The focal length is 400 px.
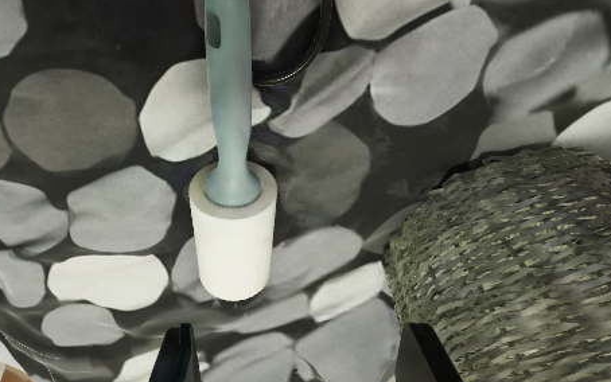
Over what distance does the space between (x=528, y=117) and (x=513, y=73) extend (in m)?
0.038

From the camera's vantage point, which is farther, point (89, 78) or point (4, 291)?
point (4, 291)

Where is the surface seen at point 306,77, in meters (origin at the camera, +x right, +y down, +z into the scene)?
(-0.001, -0.072, 0.257)

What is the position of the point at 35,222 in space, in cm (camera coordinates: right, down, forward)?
(-20.9, 2.4, 29.1)

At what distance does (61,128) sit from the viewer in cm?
24.4

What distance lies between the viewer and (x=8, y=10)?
0.193 metres

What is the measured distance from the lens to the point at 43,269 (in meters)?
0.323

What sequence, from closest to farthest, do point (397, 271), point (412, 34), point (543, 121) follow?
point (412, 34) → point (543, 121) → point (397, 271)

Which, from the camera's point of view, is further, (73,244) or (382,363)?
(382,363)

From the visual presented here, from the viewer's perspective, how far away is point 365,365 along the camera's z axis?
436 millimetres

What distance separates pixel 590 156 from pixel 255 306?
12.16 inches

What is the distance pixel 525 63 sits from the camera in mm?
283

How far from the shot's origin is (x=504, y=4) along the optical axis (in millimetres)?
250

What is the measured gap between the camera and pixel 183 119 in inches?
10.02

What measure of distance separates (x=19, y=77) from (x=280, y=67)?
0.150m

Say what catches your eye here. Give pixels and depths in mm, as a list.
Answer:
- lint roller (250, 194): 269 mm

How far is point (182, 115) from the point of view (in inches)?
9.94

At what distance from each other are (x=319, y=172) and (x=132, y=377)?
1.066 feet
